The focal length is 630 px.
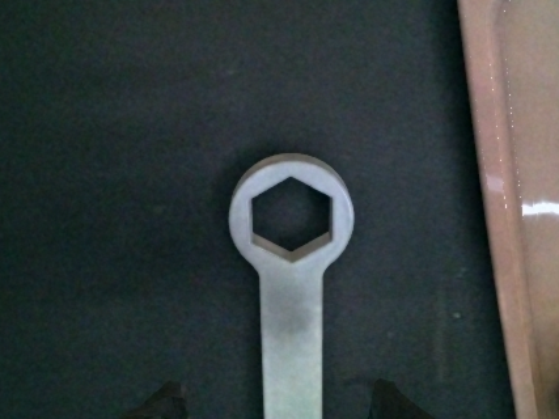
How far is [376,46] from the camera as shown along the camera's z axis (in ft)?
0.586

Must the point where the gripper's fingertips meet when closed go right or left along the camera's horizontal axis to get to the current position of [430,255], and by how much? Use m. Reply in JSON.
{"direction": "right", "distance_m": 0.049}

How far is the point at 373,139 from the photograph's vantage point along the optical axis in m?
0.188

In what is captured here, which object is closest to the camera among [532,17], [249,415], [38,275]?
[532,17]

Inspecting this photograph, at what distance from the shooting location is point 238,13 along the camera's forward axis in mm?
175

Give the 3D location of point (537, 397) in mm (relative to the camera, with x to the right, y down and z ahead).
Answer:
(85, 62, 208)

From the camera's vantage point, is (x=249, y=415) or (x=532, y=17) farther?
(x=249, y=415)

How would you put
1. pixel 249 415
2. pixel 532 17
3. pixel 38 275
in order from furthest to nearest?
1. pixel 249 415
2. pixel 38 275
3. pixel 532 17

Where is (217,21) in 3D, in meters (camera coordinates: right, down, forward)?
(-0.017, -0.053, 0.176)

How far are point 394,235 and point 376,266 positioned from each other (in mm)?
12

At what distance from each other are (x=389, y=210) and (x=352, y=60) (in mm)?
48

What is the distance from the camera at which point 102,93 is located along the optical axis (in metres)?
0.183

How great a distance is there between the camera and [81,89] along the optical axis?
0.182 metres

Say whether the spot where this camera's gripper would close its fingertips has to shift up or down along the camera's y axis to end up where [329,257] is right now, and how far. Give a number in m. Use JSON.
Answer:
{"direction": "up", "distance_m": 0.037}

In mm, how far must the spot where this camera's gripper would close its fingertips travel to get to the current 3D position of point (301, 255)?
42

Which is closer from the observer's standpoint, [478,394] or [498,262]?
[498,262]

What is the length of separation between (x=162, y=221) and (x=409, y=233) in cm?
7.8

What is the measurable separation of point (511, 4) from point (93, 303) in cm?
15.7

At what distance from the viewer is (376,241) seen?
0.200 metres

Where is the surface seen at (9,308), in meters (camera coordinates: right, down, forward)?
(-0.090, 0.033, 0.207)

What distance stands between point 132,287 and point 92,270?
1.4cm

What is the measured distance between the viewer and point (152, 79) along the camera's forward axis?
0.181 metres

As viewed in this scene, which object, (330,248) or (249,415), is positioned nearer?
(330,248)

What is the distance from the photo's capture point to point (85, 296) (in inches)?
8.11

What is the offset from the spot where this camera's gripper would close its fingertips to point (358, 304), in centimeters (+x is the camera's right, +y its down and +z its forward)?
(2.7, -2.0, 3.5)

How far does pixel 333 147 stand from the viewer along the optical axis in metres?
0.189

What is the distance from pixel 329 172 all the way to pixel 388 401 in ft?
0.212
